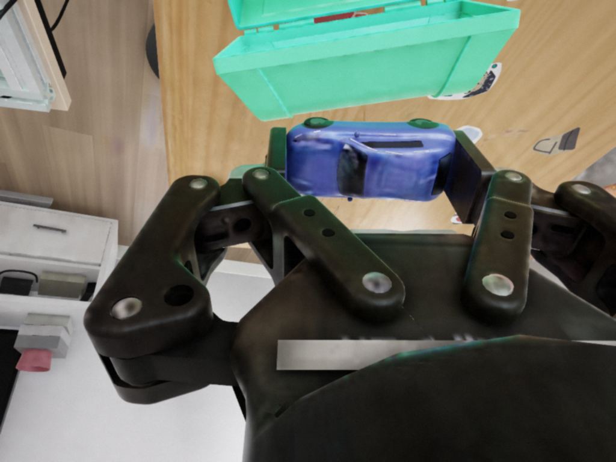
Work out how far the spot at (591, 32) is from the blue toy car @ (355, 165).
About 12.3 inches.
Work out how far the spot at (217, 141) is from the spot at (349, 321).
About 14.4 inches.
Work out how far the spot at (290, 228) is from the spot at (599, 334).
About 2.7 inches.
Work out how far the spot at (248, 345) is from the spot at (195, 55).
About 12.2 inches.
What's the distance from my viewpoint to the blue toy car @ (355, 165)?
About 5.8 inches.
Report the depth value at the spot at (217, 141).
About 16.1 inches.
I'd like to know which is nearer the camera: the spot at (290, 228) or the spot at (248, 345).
The spot at (248, 345).
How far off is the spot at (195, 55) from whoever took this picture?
About 12.7 inches.
